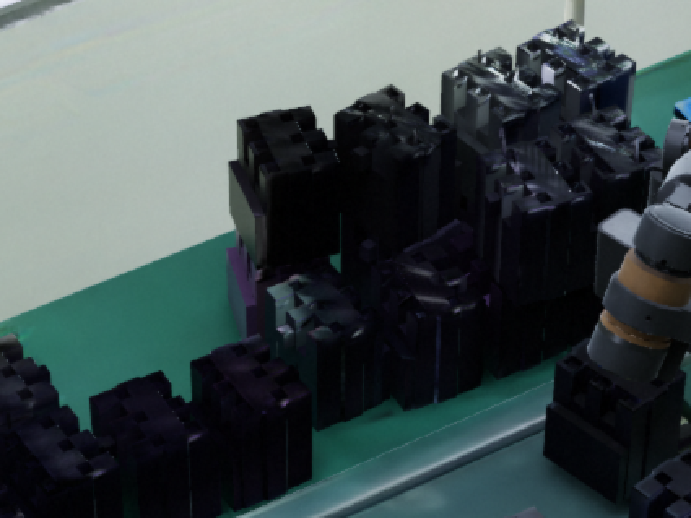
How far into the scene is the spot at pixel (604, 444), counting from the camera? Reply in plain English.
The estimated depth of the spot at pixel (604, 444) from the camera is 2.74m.

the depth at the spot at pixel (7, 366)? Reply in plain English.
As far as I can tell, the spot at pixel (7, 366) is 2.77m from the camera.

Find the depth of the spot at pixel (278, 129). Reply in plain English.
The picture puts the spot at pixel (278, 129) at a depth of 2.87m.

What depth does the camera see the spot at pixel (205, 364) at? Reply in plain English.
From where the picture was taken, the spot at pixel (205, 364) is about 2.79m away.

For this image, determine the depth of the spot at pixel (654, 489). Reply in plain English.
Seen from the camera, the spot at pixel (654, 489) lies at a depth of 2.65m.

